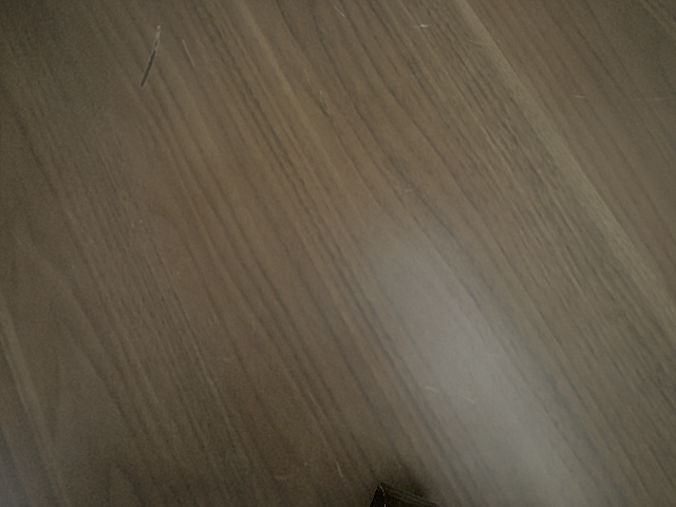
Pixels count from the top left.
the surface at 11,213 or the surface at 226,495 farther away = the surface at 11,213
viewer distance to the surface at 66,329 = 8.1 inches
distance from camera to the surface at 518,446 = 7.3 inches
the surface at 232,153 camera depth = 8.6 inches
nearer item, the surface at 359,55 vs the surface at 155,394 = the surface at 155,394
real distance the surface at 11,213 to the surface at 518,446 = 10.6 inches
